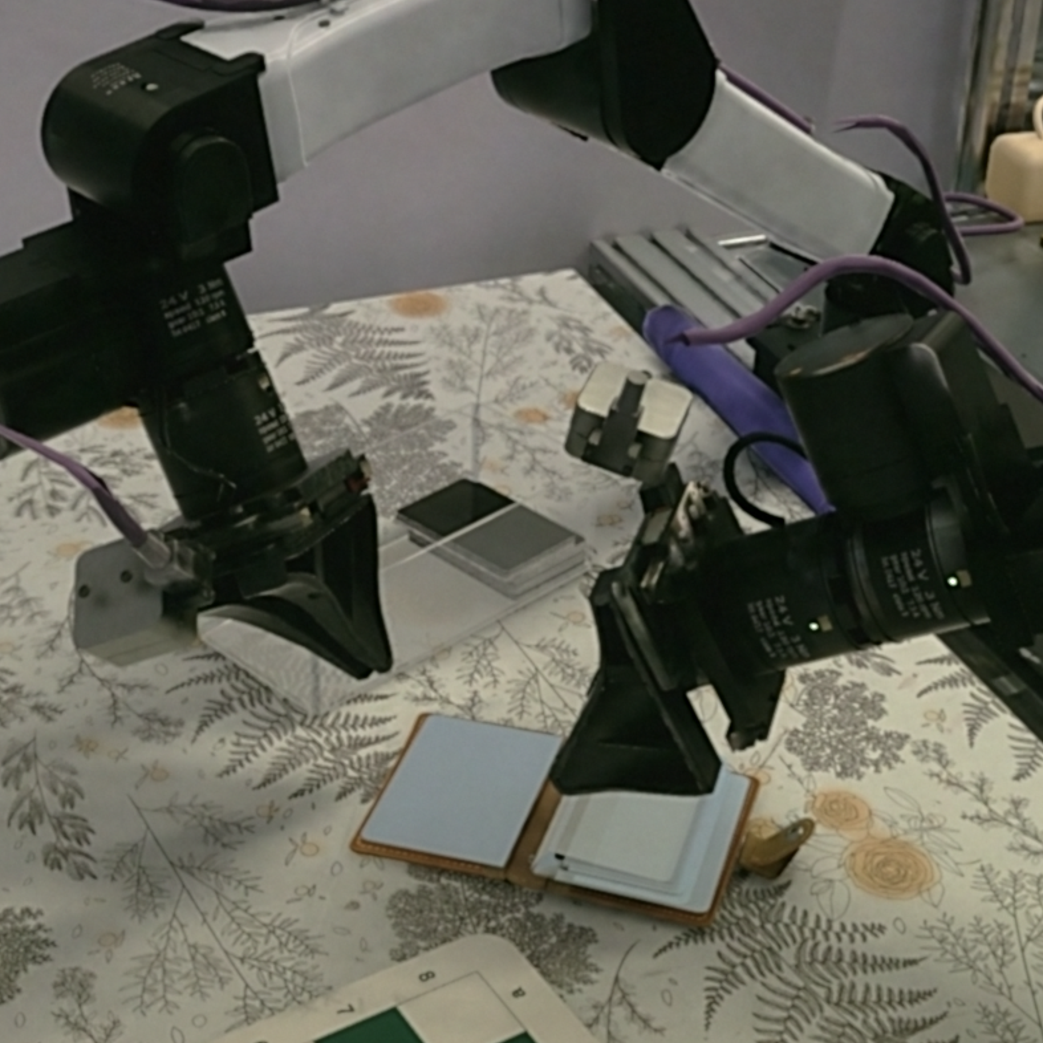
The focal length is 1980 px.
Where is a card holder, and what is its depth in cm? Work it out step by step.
Position in the image: (491, 806)
Endpoints: (390, 771), (739, 847)
Size in the image = sqrt((739 - 390)**2 + (847 - 771)**2) = 357 px
True size ~ 16.3 cm
Distance from the camera = focal length * true size / size in the image = 1980 * 16.3 / 357 = 90.4 cm
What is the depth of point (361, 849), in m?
0.86
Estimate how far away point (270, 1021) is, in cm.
77.4
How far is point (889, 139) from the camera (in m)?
1.51
